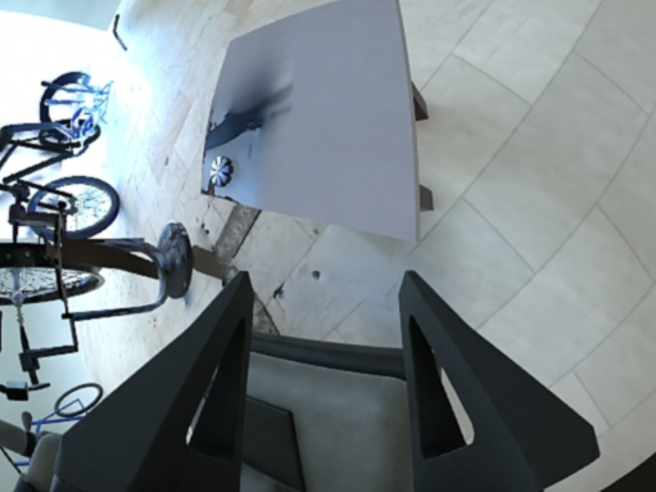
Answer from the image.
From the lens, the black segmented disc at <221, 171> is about 291 millimetres away.
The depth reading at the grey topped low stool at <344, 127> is 221 millimetres.
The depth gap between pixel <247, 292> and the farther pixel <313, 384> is 222 millimetres.
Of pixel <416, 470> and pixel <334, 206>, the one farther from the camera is pixel <334, 206>.
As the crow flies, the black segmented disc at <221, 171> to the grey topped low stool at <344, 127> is 147 millimetres.
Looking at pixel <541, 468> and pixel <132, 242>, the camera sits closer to pixel <541, 468>.
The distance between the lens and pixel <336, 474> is 277 millimetres.
